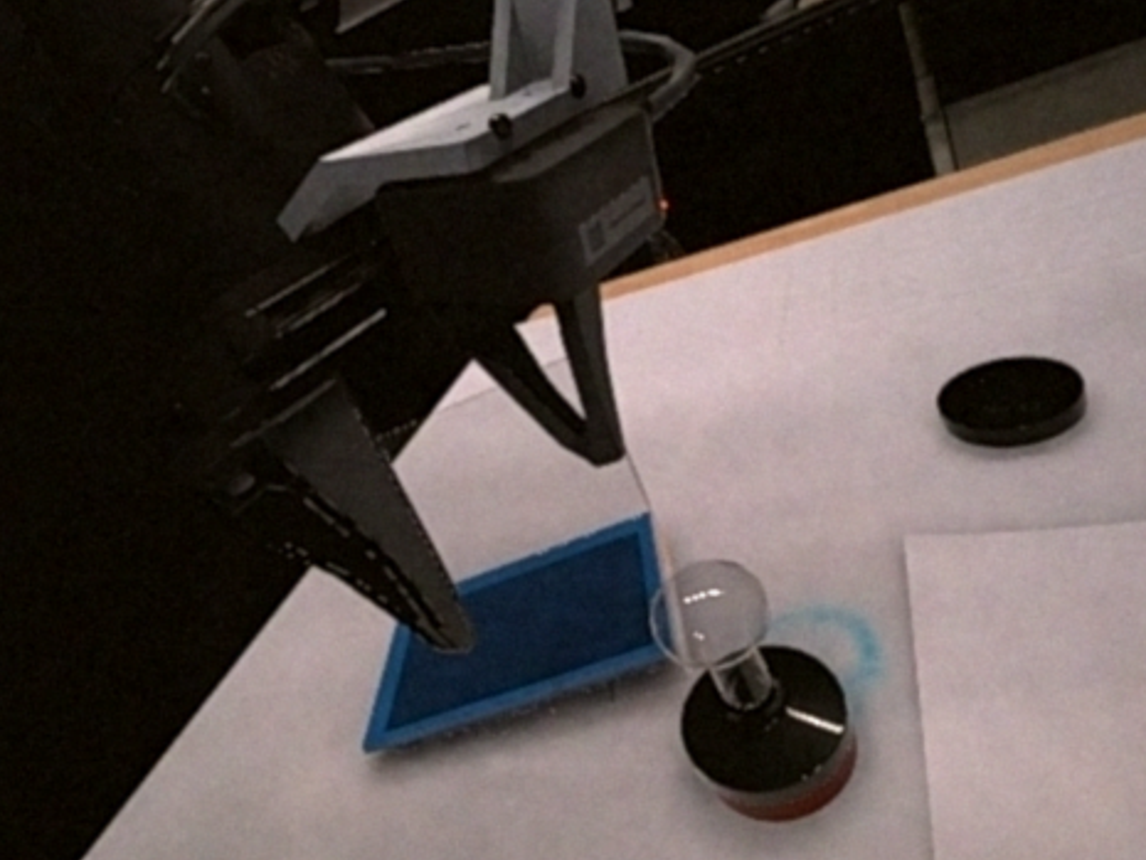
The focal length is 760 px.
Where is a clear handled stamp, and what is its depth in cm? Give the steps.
Location: (762, 752)
Edges: (658, 590), (830, 802)
Size in the image = √((830 - 658)² + (802 - 590)²) = 273 px
Actual size ≈ 7.8 cm
Distance = focal length · actual size / size in the image = 760 · 7.8 / 273 = 21.7 cm
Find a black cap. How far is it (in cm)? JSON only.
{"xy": [1001, 388], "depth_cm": 33.4}
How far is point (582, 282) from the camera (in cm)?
13.0
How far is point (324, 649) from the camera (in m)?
0.39
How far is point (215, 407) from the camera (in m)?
0.18
